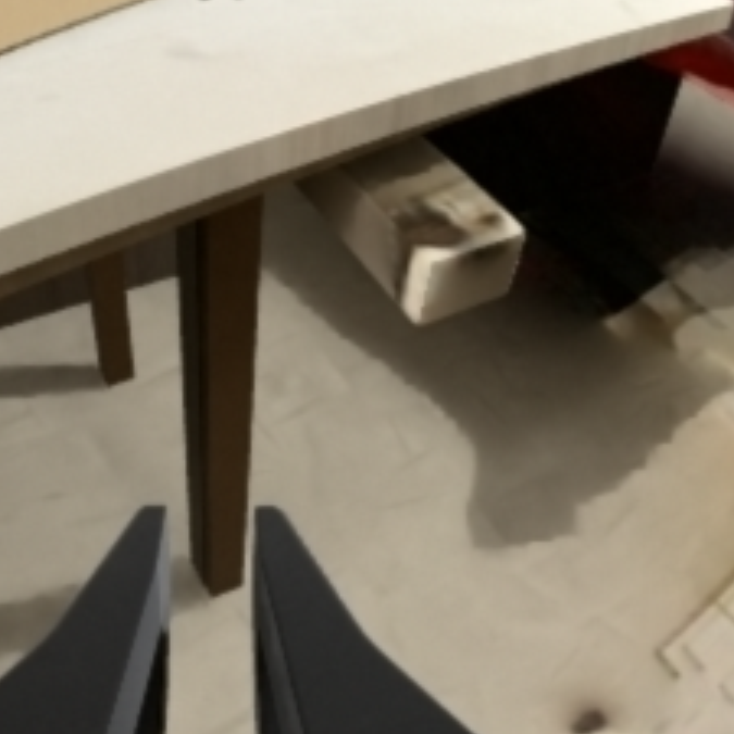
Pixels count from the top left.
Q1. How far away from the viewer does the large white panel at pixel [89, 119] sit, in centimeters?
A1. ~29.9 cm

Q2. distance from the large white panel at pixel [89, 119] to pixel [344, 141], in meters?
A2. ~0.103 m

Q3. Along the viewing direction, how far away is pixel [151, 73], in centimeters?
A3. ~32.7 cm

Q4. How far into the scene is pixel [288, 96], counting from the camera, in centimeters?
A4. ~32.5 cm

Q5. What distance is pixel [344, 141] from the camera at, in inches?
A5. ~13.1 in

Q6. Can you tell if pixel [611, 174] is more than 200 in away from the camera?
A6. no

